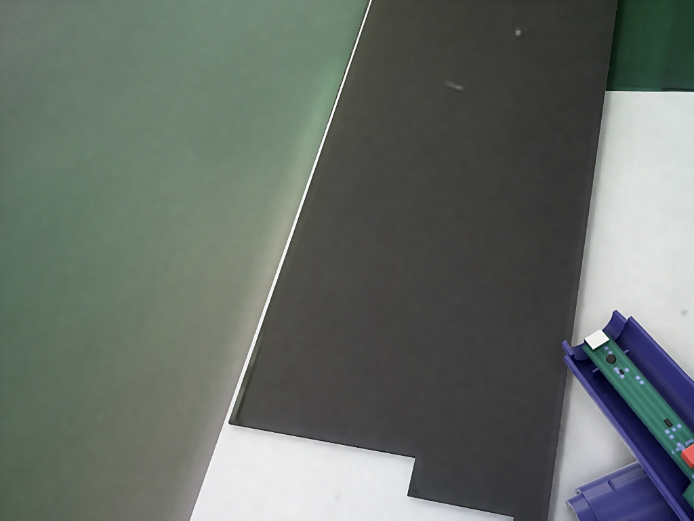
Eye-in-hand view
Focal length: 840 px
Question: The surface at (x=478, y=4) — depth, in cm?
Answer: 46.4 cm

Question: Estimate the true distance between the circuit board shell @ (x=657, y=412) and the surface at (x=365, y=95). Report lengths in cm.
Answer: 22.9 cm

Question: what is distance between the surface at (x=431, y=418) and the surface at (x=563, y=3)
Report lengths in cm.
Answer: 24.5 cm

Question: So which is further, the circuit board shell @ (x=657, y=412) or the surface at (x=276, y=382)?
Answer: the surface at (x=276, y=382)

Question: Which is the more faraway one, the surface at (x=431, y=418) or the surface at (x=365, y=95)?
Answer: the surface at (x=365, y=95)

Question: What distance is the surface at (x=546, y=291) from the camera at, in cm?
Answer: 36.0 cm

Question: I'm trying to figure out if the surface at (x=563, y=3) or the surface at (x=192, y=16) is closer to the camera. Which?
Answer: the surface at (x=563, y=3)

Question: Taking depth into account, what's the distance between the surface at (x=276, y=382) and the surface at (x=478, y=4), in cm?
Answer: 24.2 cm

